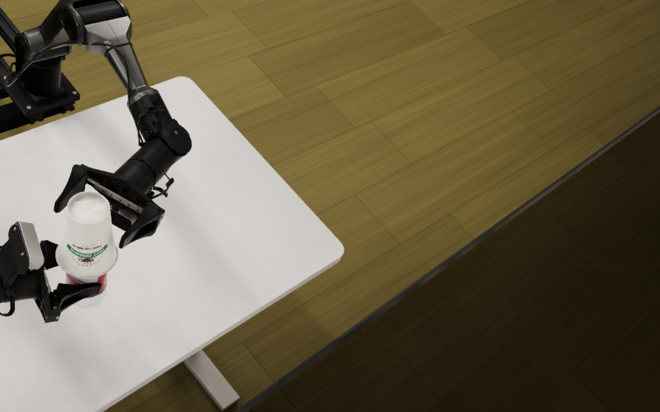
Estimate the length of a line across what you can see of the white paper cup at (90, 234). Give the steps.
Actual size ≈ 7.0 cm
Edges: (61, 234), (113, 234)
Size in pixels = 113 − 61 = 52 px
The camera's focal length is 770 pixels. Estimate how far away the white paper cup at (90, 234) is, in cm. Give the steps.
Depth = focal length × actual size / size in pixels = 770 × 7.0 / 52 = 103.7 cm
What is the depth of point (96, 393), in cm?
131.0
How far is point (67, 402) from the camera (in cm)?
128.6
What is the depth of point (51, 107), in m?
1.618
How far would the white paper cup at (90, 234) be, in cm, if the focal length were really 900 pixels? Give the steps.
Depth = focal length × actual size / size in pixels = 900 × 7.0 / 52 = 121.2 cm
